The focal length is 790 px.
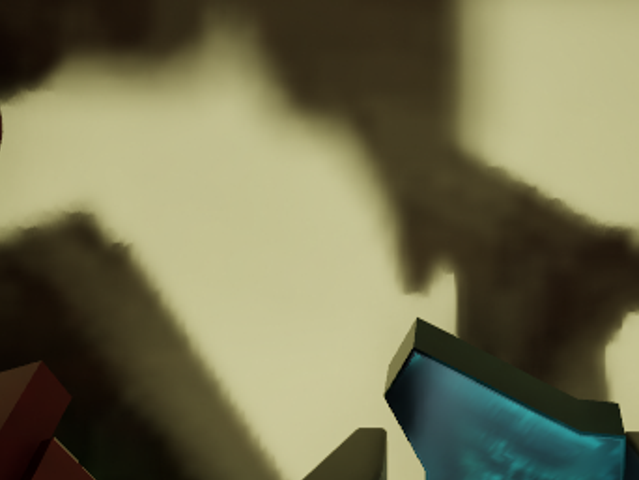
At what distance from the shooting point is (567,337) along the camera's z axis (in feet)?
0.411

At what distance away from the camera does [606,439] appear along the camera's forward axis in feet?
0.316

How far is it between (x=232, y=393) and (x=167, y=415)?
0.049ft

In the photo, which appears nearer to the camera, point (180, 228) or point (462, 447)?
point (462, 447)

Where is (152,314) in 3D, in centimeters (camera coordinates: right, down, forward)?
(-2.8, 1.3, 13.8)

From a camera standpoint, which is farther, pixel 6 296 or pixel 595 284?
pixel 6 296

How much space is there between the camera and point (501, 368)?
9.9 centimetres

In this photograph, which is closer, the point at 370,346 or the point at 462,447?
the point at 462,447

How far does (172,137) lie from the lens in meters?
0.119

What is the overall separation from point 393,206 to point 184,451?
0.069m

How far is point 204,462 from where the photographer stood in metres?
0.155

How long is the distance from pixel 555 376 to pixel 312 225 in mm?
49

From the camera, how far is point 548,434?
0.097 meters

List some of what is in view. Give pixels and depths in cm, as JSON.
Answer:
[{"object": "teal ribbed block", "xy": [473, 411], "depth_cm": 9.8}]

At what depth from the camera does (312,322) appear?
13.3 centimetres

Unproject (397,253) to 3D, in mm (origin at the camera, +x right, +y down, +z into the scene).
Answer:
(12, 2, 123)

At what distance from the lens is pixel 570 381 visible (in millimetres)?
130
